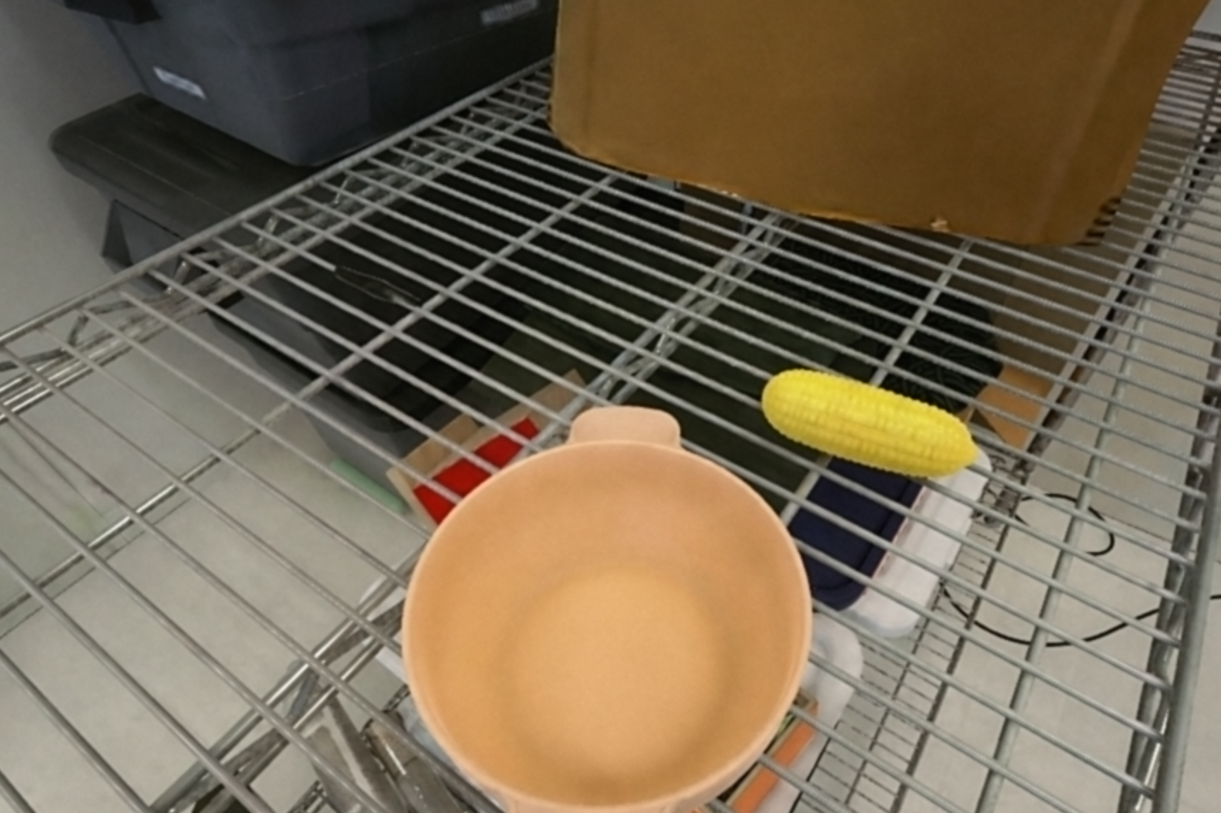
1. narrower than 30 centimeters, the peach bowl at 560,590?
yep
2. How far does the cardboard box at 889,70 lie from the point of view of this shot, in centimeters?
39.7 centimeters
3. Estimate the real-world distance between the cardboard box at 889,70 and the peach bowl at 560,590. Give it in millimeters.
335 millimeters
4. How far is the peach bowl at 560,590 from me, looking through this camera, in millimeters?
264 millimeters
